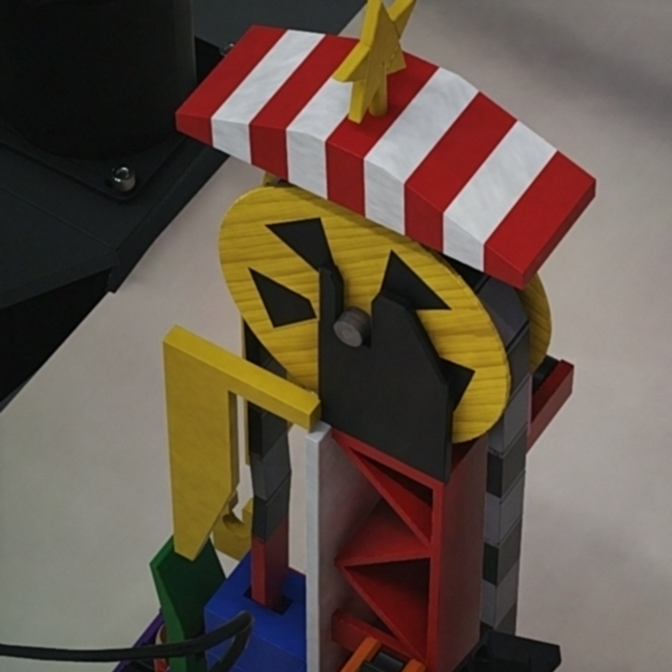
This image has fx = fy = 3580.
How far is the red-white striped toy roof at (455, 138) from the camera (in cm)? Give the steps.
Real size ~ 9.3 cm
Endpoints: (240, 39), (590, 201)
Size in pixels = sqrt((590 - 240)**2 + (201 - 39)**2) = 386 px
Distance from the camera = focal length * real size / size in pixels = 3580 * 9.3 / 386 = 86.3 cm
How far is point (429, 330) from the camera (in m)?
0.826
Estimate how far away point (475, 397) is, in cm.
83.4
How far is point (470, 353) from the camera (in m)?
0.823
